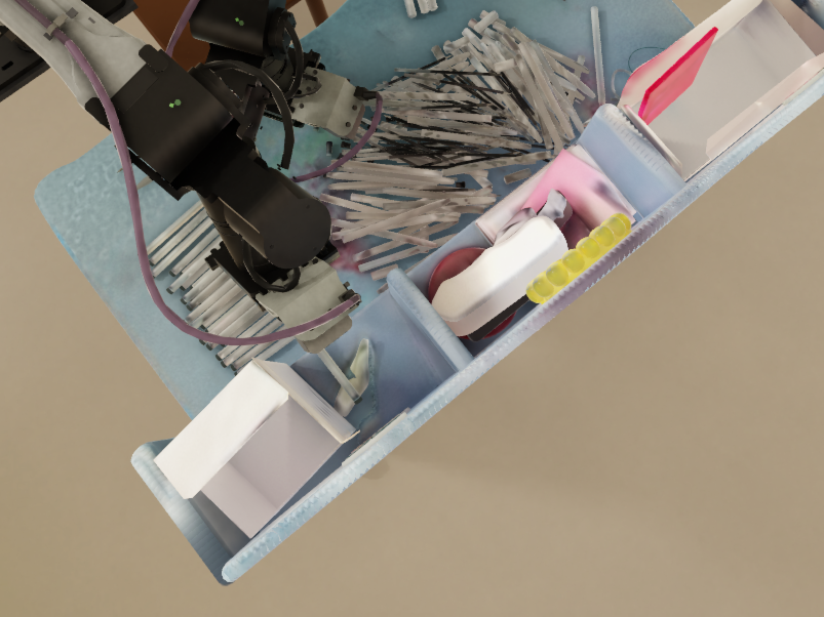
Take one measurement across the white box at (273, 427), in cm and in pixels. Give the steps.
Physical span ≈ 13.1 cm
Edge pixels: (207, 497), (311, 388)
Span in the image = √((311 - 207)² + (497 - 388)²) = 151 px
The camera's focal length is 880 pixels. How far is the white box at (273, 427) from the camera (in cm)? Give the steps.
Distance from the camera = focal length · physical span / span in the image = 880 · 13.1 / 151 = 76.3 cm
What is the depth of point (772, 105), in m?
0.738
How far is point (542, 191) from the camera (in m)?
0.869
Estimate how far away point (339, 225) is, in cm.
99.8
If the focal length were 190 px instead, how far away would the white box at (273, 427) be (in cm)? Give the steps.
Distance from the camera = focal length · physical span / span in the image = 190 · 13.1 / 151 = 16.5 cm
